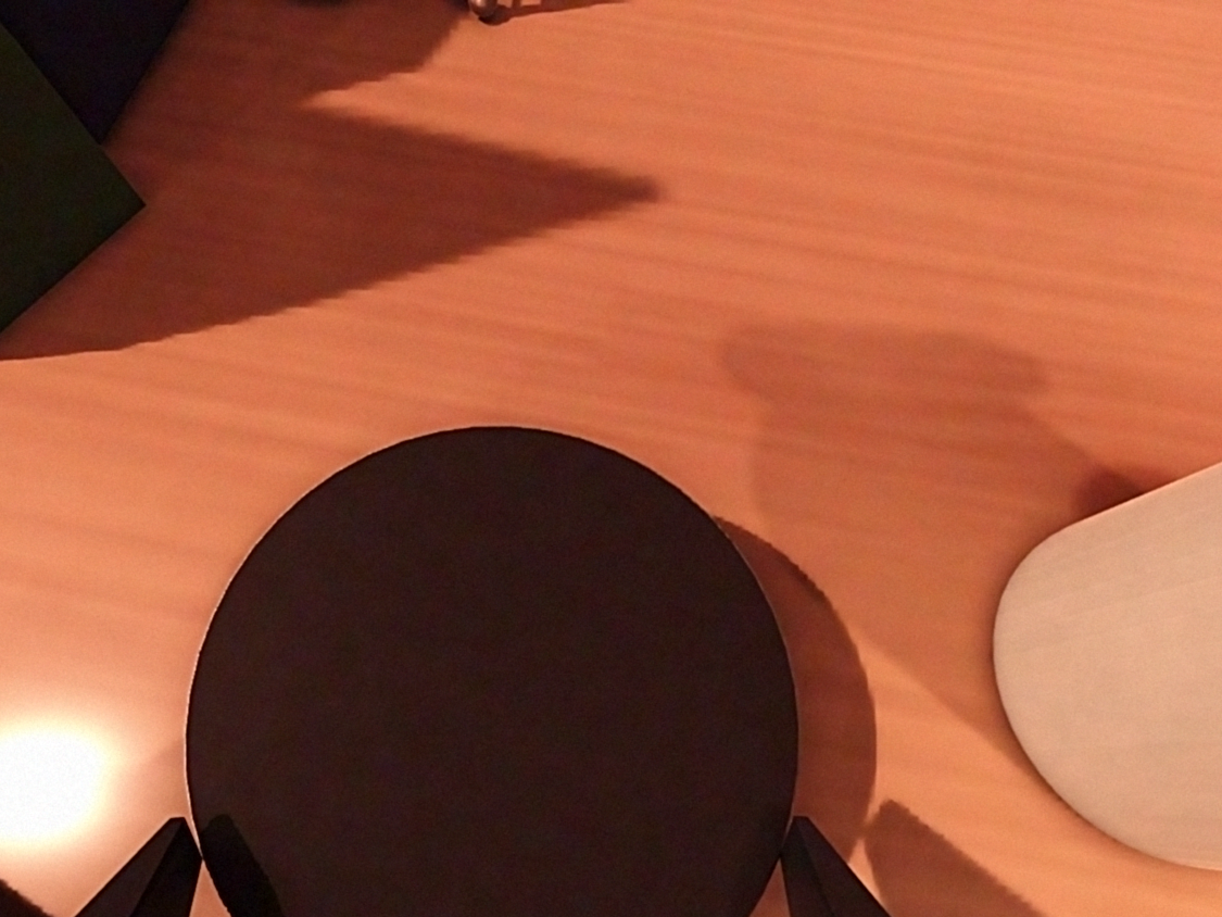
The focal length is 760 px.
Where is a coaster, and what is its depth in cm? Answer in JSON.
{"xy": [547, 674], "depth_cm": 11.6}
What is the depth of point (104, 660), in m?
0.160
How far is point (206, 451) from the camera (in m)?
0.175
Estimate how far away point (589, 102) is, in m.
0.208
